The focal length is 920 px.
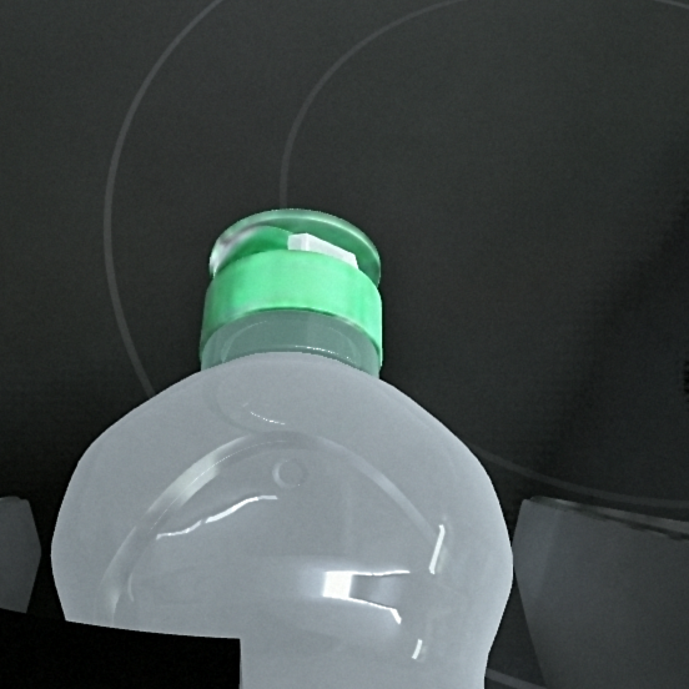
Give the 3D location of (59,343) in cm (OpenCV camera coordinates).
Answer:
(-5.8, 0.0, 18.4)

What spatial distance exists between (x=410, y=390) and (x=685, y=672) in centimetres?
10.6

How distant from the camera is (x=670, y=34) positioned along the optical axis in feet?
0.830

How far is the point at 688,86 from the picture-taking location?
24.2 centimetres

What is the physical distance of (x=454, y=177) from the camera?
0.715 ft

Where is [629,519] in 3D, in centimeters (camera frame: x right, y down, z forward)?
(2.9, 1.8, 9.6)

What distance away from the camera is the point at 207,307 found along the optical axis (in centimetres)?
15.0

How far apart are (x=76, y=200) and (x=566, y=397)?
11.4cm

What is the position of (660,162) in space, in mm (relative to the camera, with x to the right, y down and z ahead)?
(74, -42, 225)

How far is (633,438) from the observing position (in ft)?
0.596

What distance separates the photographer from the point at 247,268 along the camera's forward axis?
5.76 inches

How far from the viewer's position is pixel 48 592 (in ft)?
0.507

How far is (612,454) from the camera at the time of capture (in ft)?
0.588

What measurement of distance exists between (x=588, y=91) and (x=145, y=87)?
10.9cm

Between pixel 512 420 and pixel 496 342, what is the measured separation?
18 millimetres

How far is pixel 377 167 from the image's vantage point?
218mm

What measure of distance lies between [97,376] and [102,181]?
0.172 ft
